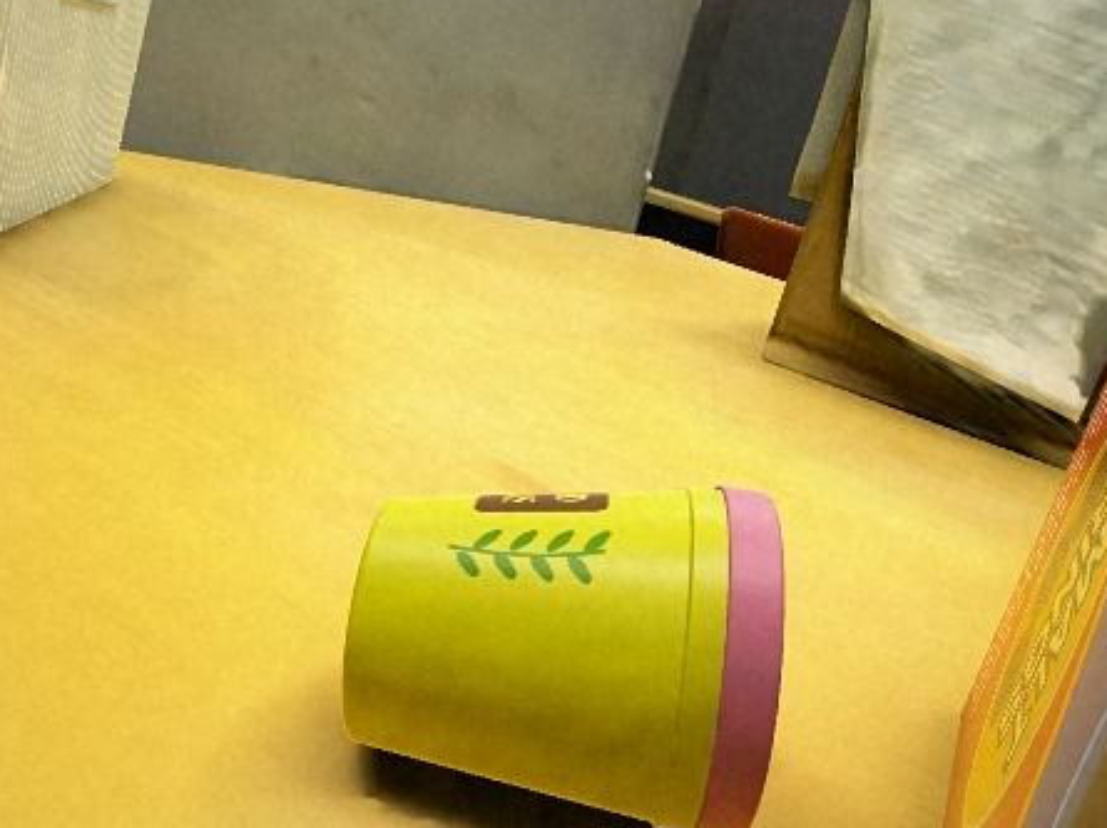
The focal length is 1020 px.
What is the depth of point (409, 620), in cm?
13.4
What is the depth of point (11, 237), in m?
0.38
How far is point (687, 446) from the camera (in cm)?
36.5
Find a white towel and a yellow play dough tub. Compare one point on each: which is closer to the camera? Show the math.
White towel: pixel (996, 232), depth ≈ 51.2 cm
Yellow play dough tub: pixel (568, 598), depth ≈ 13.3 cm
Depths: 13.3 < 51.2
Closer: yellow play dough tub
